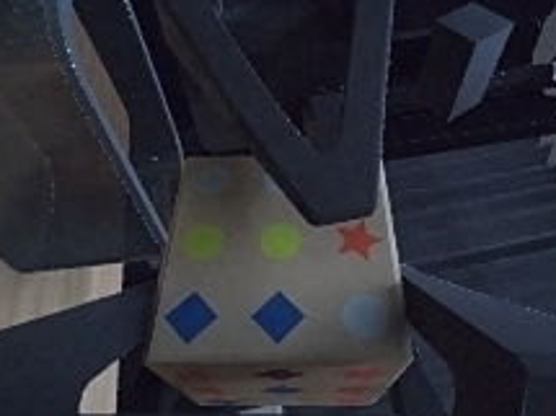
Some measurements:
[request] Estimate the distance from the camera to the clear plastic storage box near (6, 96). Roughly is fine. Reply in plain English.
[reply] The camera sees the clear plastic storage box near (6, 96) at a depth of 0.21 metres.
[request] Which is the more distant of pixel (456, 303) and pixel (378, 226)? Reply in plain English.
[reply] Comparing how far pixel (456, 303) and pixel (378, 226) are from the camera, the farther is pixel (378, 226).
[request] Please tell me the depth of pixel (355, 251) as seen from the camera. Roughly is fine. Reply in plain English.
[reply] Seen from the camera, pixel (355, 251) lies at a depth of 0.09 metres.
